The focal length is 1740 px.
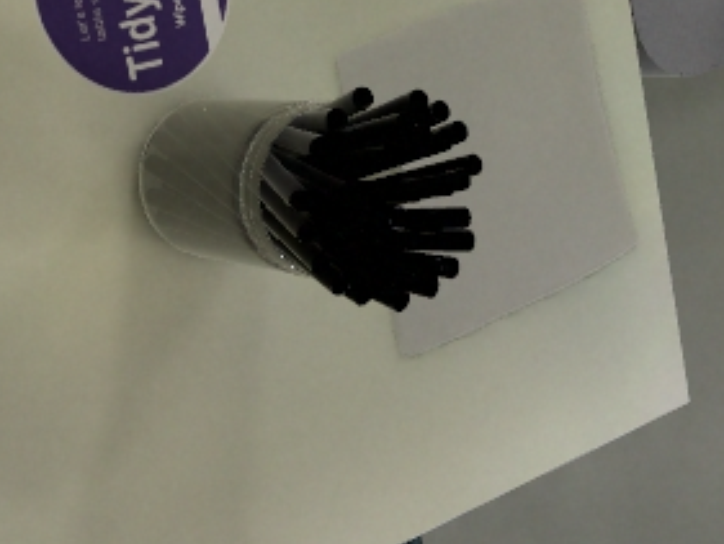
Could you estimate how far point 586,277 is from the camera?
121.7 centimetres

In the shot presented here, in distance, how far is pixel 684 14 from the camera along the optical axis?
183.1 cm

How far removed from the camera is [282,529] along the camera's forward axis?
108.9 cm

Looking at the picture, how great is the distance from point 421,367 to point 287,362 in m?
0.105

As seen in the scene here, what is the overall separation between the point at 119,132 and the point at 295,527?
0.902 ft

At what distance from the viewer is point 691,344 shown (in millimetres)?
2354

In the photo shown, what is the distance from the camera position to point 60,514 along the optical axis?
100.0 centimetres

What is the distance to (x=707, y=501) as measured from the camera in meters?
2.403

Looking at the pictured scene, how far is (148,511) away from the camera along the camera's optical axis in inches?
40.66

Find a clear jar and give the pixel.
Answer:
[199,197]

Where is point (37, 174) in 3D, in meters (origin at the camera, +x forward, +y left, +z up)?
(0.972, 0.179, 0.054)

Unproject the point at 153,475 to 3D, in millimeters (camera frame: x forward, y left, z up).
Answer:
(1032, 122, -120)

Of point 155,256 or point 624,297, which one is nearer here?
point 155,256

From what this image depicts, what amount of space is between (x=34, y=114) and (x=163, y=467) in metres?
0.222

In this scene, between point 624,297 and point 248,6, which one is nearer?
point 248,6

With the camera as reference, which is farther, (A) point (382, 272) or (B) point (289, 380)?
(B) point (289, 380)

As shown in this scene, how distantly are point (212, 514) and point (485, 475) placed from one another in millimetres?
213

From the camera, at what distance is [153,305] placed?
1021mm
